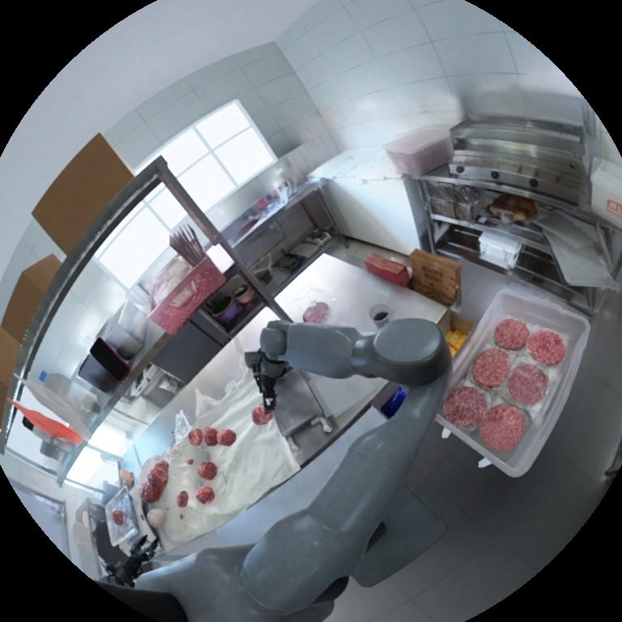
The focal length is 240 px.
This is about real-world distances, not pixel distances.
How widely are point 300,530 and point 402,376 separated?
228 millimetres

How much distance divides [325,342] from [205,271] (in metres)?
0.377

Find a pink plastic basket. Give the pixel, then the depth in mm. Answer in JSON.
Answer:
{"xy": [166, 304], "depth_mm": 548}

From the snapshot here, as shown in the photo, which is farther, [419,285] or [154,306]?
[419,285]

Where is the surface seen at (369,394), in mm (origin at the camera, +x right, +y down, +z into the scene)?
(175, 248, 670)

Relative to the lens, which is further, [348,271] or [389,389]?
[348,271]

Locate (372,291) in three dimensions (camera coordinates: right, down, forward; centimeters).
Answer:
(24.1, -7.5, 91.9)

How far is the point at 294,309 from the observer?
3.529ft

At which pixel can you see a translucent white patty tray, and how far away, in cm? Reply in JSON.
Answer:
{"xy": [574, 326], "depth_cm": 43.5}

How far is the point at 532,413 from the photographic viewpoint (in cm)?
43.4

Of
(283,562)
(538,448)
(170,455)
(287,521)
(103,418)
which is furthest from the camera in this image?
(170,455)

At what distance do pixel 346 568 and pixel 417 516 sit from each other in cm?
107.3

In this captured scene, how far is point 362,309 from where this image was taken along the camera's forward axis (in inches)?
34.95

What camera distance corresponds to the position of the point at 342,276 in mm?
1062

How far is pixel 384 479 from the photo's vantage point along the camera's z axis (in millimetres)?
208

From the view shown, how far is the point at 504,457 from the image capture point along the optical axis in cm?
41.3

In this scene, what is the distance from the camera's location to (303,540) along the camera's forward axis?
6.51 inches

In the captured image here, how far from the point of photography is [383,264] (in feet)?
2.948

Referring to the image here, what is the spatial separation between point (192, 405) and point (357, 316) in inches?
34.53
